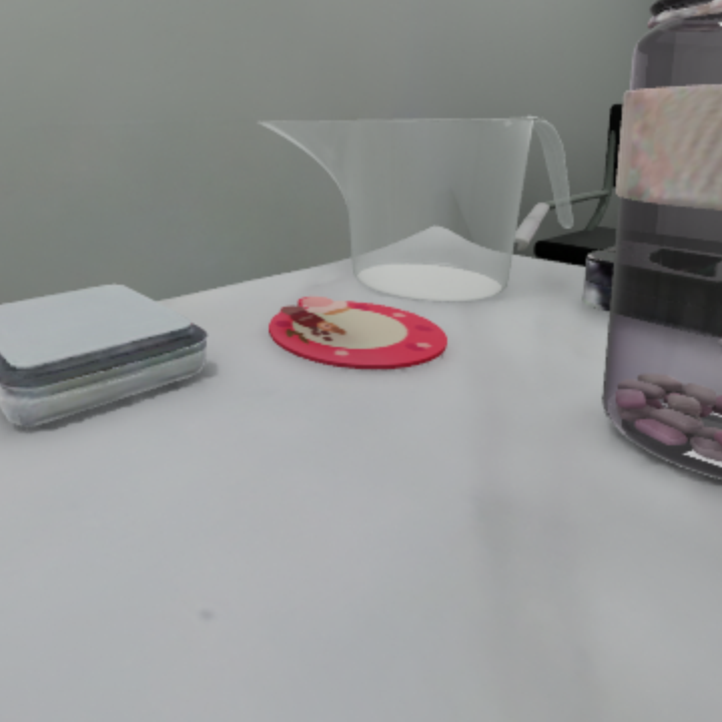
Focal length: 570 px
The z-distance from the camera to the red patterned coaster at 374,333 is 39.2 centimetres.
Between point 77,614 and the clear plastic measuring jug at 442,237, the more distant from the lens is the clear plastic measuring jug at 442,237.
The photo places point 442,37 at a depth of 167.5 centimetres.
Of point 155,187 and point 484,470, the shallower in depth is point 484,470.
The range from the camera to point 618,183 is 27.2 centimetres.
As far as I can tell, point 372,668 is 18.0 centimetres from the camera.
The distance between the camera and point 662,480 comes out to 28.2 centimetres.
